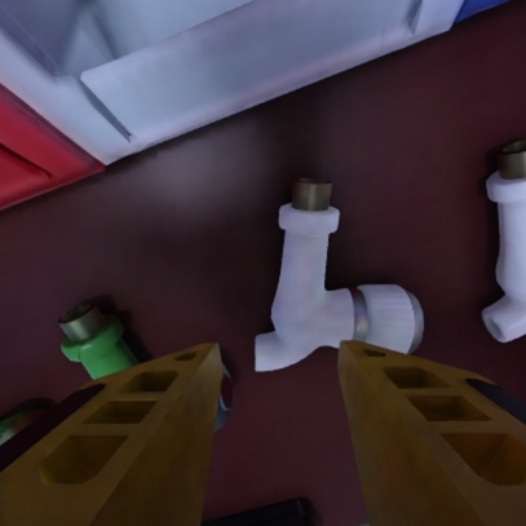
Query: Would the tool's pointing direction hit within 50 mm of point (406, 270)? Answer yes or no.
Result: No.
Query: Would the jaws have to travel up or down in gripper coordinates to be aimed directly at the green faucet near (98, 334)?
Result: Down.
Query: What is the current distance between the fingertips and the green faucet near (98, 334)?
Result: About 100 mm.
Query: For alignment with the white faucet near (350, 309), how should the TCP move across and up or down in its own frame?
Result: Right by 36 mm, down by 11 mm.
